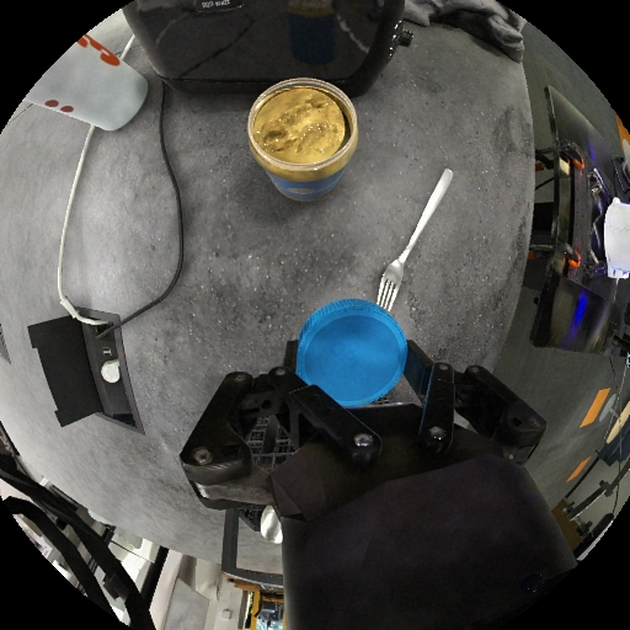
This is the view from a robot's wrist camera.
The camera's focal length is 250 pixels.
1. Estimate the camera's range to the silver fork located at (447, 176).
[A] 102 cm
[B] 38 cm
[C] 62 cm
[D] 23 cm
[D] 23 cm
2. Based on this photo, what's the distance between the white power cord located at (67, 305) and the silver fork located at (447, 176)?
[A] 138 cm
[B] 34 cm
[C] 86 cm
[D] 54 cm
[D] 54 cm
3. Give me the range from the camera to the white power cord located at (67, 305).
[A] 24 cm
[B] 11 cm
[A] 24 cm
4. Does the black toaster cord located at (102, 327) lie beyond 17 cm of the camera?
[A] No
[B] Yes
[B] Yes
